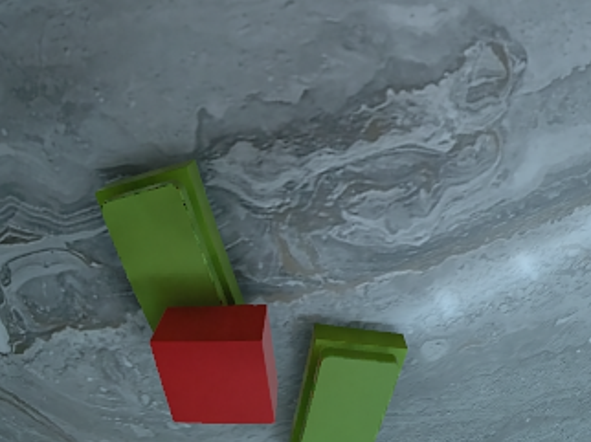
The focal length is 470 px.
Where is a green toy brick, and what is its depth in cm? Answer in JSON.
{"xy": [160, 213], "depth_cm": 12.8}
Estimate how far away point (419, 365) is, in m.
0.161
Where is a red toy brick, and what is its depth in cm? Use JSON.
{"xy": [224, 362], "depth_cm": 11.9}
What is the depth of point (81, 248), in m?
0.147
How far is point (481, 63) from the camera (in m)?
0.132
